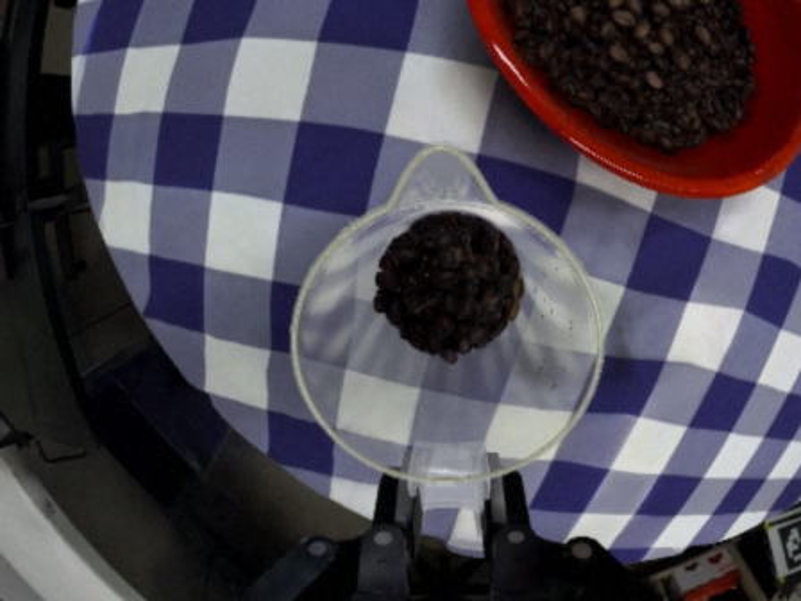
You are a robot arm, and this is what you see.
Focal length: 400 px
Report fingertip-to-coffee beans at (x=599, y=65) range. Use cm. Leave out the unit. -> 17.5
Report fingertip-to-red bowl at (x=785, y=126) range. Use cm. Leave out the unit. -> 20.1
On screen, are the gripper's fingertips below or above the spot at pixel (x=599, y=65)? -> below
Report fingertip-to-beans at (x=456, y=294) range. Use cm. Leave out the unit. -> 6.9
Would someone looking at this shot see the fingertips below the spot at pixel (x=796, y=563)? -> no
